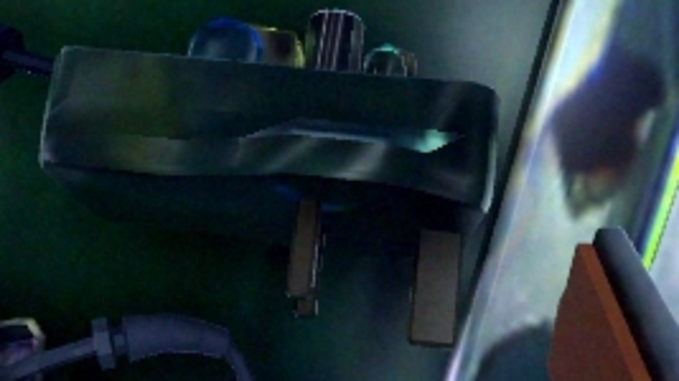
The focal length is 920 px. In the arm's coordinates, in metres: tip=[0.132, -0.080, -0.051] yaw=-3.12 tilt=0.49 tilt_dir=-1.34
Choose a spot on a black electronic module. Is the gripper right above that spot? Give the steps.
Black electronic module: pixel (130, 123)
Where the gripper would land: (294, 239)
Offset right in the picture: about -0.022 m
Offset up in the picture: about 0.024 m
Picture right, in the arm's axes = (cos(yaw), sin(yaw)) = (cos(-3.12), sin(-3.12)) = (-1.000, -0.022)
Picture up, in the arm's axes = (-sin(yaw), cos(yaw)) = (0.022, -1.000)
Move = offset right * picture right + offset up * picture up = -0.022 * (-1.000, -0.022) + 0.024 * (0.022, -1.000) = (0.023, -0.024) m
Goal = tip + move = (0.132, -0.080) + (0.023, -0.024) = (0.155, -0.104) m
Length of the move = sqrt(0.023^2 + (-0.024)^2) = 0.033 m
Lined up (within 0.02 m)? 0.033 >= 0.02, so no
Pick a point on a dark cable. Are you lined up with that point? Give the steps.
Dark cable: pixel (166, 328)
Where the gripper would land: (294, 239)
Offset right in the picture: about -0.023 m
Offset up in the picture: about -0.016 m
Picture right, in the arm's axes = (cos(yaw), sin(yaw)) = (cos(-3.12), sin(-3.12)) = (-1.000, -0.022)
Picture up, in the arm's axes = (-sin(yaw), cos(yaw)) = (0.022, -1.000)
Move = offset right * picture right + offset up * picture up = -0.023 * (-1.000, -0.022) + (-0.016) * (0.022, -1.000) = (0.023, 0.017) m
Goal = tip + move = (0.132, -0.080) + (0.023, 0.017) = (0.155, -0.063) m
Length of the move = sqrt(0.023^2 + 0.017^2) = 0.029 m
Lined up (within 0.02 m)? 0.029 >= 0.02, so no
